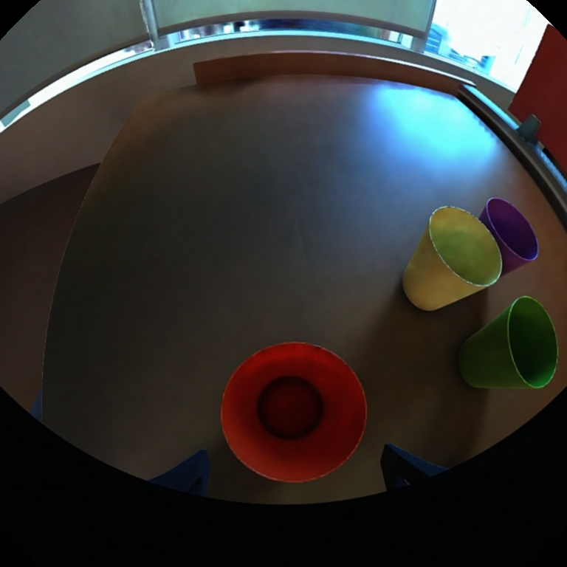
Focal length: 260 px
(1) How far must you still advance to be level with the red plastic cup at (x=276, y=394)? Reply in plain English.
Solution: Along where the gripper points, the separation between its tips and the red plastic cup at (x=276, y=394) is 9.5 cm.
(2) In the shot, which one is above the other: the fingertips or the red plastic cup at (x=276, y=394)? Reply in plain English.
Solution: The red plastic cup at (x=276, y=394) appears above the fingertips in the shot.
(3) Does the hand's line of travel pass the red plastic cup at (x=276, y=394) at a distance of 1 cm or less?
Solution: Nope.
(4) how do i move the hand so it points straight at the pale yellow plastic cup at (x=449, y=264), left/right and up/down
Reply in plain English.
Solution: To face the pale yellow plastic cup at (x=449, y=264) head-on, the hand should translate 16.9 cm to the right and 9.3 cm up.
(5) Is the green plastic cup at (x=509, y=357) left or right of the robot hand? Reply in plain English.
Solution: To reach the green plastic cup at (x=509, y=357), the hand has to go right.
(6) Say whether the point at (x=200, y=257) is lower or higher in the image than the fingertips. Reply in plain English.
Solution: The point at (x=200, y=257) is higher in the image.
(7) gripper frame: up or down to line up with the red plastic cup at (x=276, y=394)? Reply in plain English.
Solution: For pointing at the red plastic cup at (x=276, y=394), the required vertical shift in the gripper's frame is down.
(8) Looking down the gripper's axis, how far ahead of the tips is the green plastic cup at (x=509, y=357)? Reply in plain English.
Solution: The forward offset of the green plastic cup at (x=509, y=357) from the gripper's fingertips along the approach axis is 2.9 cm.
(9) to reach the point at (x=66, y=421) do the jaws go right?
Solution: Nope.
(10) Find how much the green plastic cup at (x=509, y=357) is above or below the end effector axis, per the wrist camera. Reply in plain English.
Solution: Viewed through the wrist-mounted camera, the green plastic cup at (x=509, y=357) is displaced vertically from the gripper's boresight by 3.1 cm up.
